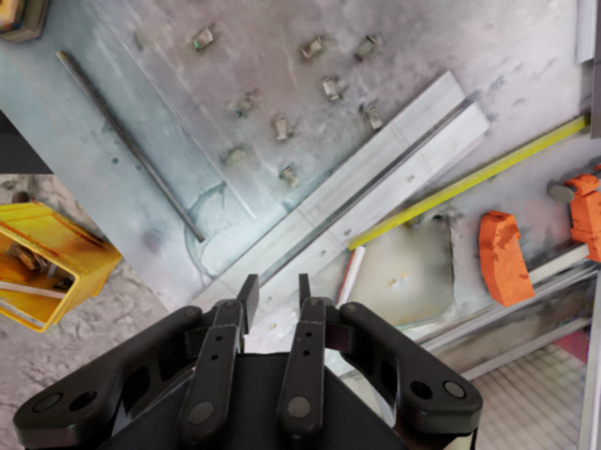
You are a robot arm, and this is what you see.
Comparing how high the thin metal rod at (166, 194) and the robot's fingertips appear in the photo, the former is higher.
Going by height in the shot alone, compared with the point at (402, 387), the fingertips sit higher.
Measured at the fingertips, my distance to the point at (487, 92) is 23.2 centimeters.
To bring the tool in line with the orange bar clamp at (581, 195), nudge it right.
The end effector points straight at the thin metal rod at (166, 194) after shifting 9.9 centimeters left and 6.5 centimeters up.
